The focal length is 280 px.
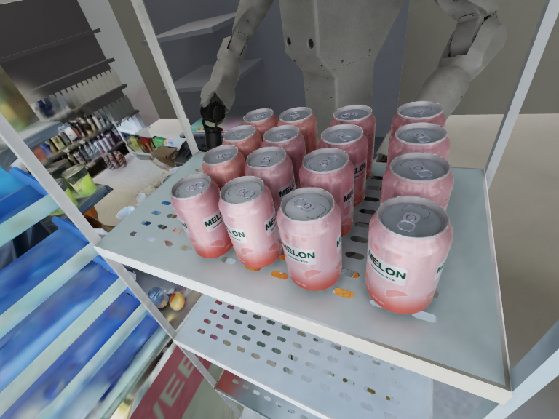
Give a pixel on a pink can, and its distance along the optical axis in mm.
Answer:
[414, 273], 250 mm

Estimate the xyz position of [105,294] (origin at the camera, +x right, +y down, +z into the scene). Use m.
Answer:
(-0.371, 0.182, 0.555)

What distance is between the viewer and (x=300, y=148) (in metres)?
0.407

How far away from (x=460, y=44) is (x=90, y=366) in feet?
3.901

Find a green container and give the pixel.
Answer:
[86, 185]

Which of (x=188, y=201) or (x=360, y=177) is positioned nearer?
(x=188, y=201)

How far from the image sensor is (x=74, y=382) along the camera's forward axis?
0.525 meters

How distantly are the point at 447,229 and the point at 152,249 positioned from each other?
0.391m

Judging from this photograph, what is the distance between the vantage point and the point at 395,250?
0.791 feet

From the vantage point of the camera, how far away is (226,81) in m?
0.968

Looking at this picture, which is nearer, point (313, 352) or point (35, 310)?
point (35, 310)

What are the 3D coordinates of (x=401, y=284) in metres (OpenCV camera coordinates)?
(0.107, 0.068, 0.264)

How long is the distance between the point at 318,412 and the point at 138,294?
1.401ft

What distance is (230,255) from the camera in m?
0.396

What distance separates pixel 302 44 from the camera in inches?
33.36

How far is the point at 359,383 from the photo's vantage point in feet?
1.885

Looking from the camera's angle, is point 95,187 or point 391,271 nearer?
point 391,271

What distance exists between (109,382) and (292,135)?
0.713 metres

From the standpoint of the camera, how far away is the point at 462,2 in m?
0.741

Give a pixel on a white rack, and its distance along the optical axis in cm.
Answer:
(473, 332), 28.2 cm
